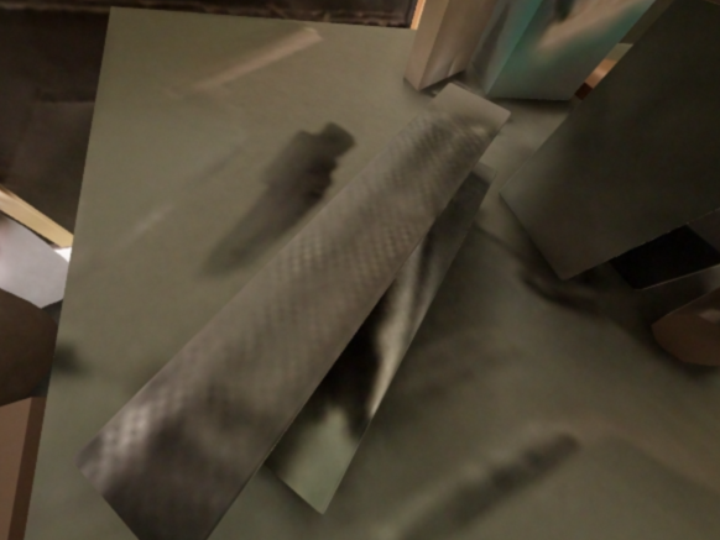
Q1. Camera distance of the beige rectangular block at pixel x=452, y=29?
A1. Maybe 192 millimetres.

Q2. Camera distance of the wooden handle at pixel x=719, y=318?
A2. Maybe 110 millimetres.

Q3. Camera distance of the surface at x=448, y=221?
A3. Maybe 103 millimetres.

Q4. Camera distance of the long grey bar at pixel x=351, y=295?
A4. Maybe 51 millimetres.

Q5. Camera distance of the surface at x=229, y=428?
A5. Maybe 38 millimetres.

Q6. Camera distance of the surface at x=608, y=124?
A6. Maybe 106 millimetres.

